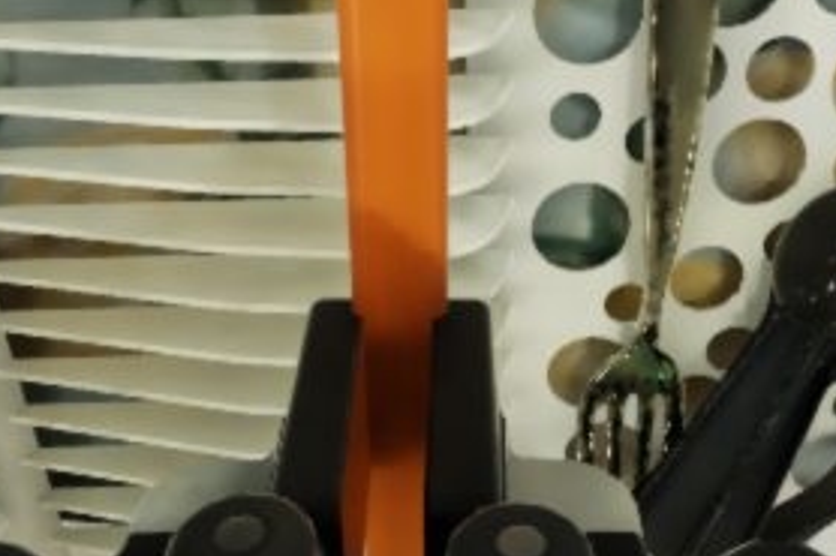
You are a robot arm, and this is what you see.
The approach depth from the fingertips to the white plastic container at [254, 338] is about 0.104m.
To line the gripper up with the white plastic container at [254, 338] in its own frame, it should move 0.041m to the left and 0.063m down.
